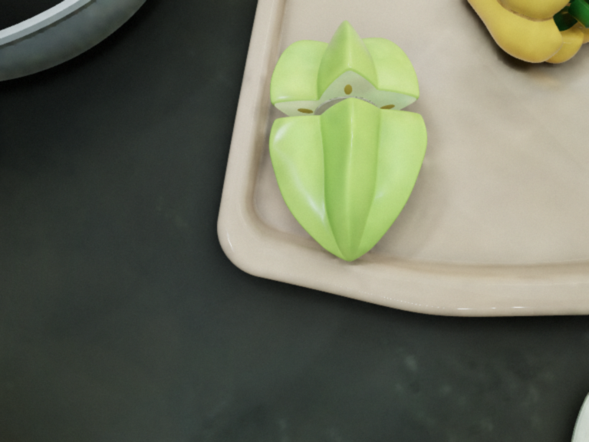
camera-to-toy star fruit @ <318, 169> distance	19 centimeters
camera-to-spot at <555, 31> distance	20 centimeters
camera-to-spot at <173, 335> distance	20 centimeters
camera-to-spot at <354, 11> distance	24 centimeters
